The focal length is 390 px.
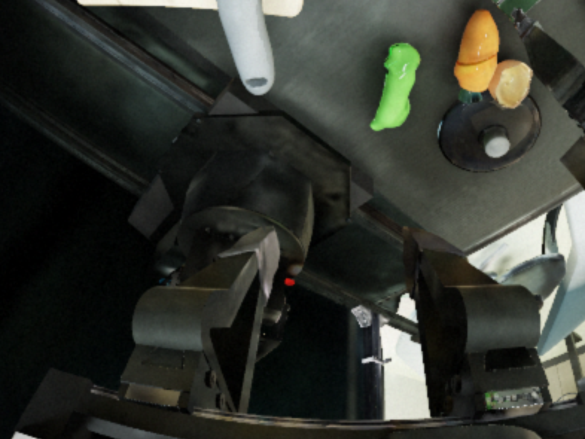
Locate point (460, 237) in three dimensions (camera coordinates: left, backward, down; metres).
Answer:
(-0.226, -0.500, 0.027)

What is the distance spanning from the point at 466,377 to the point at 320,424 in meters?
0.036

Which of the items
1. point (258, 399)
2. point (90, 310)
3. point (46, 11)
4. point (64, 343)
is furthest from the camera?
point (258, 399)

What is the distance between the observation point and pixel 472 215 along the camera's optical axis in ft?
1.521

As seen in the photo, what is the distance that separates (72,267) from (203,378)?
0.381 metres

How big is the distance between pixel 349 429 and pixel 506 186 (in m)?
0.430

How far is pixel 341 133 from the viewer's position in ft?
1.289

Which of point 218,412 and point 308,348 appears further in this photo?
point 308,348

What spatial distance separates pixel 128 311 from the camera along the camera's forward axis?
0.443 m

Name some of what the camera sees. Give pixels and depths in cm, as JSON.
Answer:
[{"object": "orange toy carrot", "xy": [465, 73], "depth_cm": 28.8}, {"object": "green elongated toy", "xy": [398, 79], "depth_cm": 30.4}]

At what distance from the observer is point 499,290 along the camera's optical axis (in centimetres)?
8.8

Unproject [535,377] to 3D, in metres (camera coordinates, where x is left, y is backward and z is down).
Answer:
(-0.054, -0.074, 0.039)

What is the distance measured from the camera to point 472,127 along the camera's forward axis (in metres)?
0.351

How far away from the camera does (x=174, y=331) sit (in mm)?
94

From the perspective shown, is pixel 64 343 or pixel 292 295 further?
pixel 292 295

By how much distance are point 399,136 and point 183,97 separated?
222 mm

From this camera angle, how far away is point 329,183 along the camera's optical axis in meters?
0.390

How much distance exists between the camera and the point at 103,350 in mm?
405
